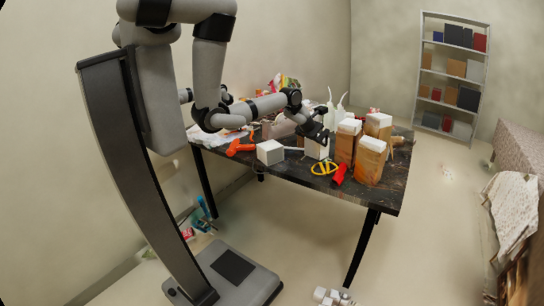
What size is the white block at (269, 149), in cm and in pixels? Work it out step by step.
Real size ≈ 10.0 cm
Endpoints: (267, 140), (274, 163)
Size in pixels = √((274 − 267)² + (163 − 140)²) = 24 px
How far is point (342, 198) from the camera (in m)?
0.683
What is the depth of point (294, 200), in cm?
172.1
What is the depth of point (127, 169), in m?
0.438
